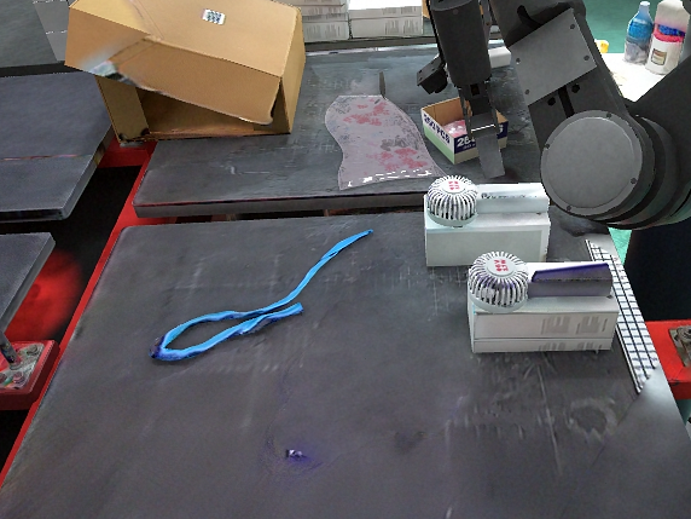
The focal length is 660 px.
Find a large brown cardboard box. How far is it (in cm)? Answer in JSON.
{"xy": [238, 67], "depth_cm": 98.3}
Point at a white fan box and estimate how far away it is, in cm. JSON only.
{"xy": [540, 330], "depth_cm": 67.1}
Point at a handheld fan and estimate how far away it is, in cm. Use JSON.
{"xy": [596, 275], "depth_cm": 64.9}
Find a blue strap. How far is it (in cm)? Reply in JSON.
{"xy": [263, 321], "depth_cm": 74.6}
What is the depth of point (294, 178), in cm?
96.7
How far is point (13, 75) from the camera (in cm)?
136.5
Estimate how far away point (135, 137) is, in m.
1.087
